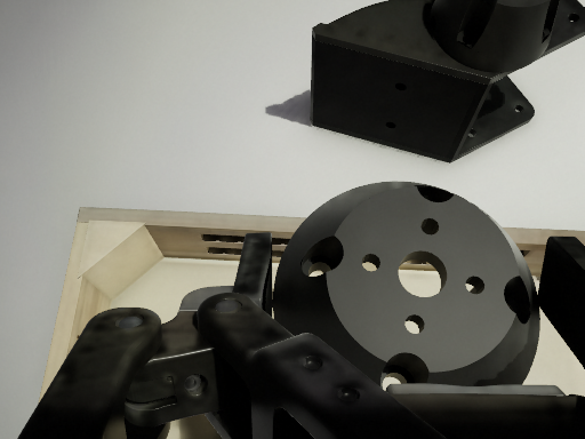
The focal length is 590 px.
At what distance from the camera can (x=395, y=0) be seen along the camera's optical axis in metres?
0.315

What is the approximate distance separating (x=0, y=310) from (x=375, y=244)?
0.277m

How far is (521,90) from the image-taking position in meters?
0.398

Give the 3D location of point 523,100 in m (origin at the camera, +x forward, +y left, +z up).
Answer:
(0.389, -0.152, 0.079)

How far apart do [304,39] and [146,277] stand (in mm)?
199

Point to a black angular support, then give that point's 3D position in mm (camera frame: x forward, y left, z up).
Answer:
(387,46), at (303, -49, 89)

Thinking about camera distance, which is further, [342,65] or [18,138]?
[18,138]

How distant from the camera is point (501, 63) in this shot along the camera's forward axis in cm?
29.1

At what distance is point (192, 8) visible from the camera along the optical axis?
1.409 feet

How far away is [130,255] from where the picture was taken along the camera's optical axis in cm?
31.9

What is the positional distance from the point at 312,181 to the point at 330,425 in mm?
297

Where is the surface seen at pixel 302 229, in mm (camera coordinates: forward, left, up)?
(170, -3, -3)

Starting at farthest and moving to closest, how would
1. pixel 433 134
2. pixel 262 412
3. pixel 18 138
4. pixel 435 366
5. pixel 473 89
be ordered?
pixel 18 138, pixel 433 134, pixel 473 89, pixel 435 366, pixel 262 412

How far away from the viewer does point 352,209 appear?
0.494 ft

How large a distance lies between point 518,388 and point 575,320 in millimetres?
53

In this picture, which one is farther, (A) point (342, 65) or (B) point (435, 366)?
(A) point (342, 65)

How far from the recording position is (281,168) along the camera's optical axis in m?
0.377

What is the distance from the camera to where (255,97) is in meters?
0.398
